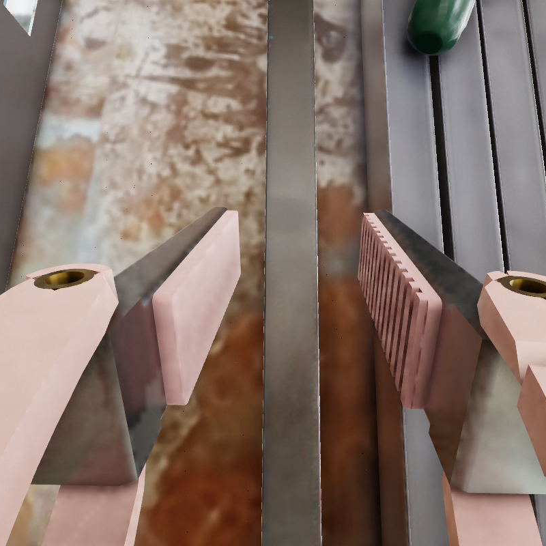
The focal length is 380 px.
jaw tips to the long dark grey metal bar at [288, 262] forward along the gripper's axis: 20 mm.
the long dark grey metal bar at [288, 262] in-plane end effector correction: Left by 4 mm, down by 12 mm.
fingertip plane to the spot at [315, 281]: 16 mm.
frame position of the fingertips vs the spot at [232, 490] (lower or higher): Higher.
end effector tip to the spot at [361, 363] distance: 79 mm.
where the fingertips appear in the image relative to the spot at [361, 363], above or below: Above.
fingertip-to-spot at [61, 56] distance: 173 mm.
